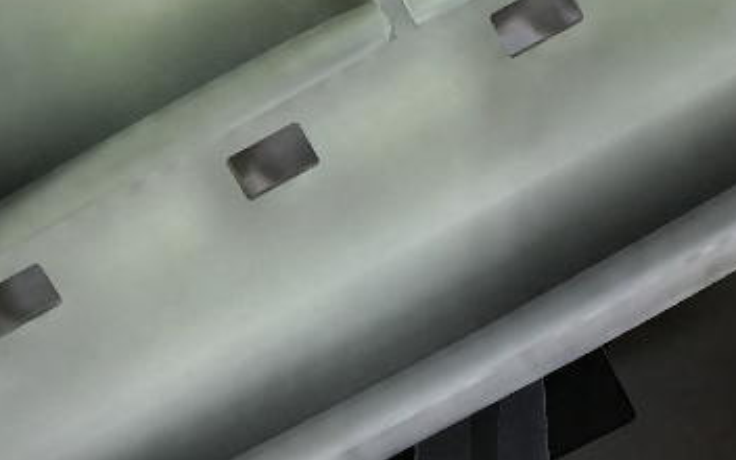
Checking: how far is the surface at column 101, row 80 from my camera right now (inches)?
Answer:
6.9
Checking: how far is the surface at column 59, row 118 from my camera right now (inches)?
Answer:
6.9
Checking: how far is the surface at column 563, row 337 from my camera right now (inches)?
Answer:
4.7
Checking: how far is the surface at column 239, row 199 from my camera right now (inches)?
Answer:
5.1
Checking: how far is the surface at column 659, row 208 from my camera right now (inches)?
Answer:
5.2
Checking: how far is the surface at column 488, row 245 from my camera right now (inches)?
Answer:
5.2
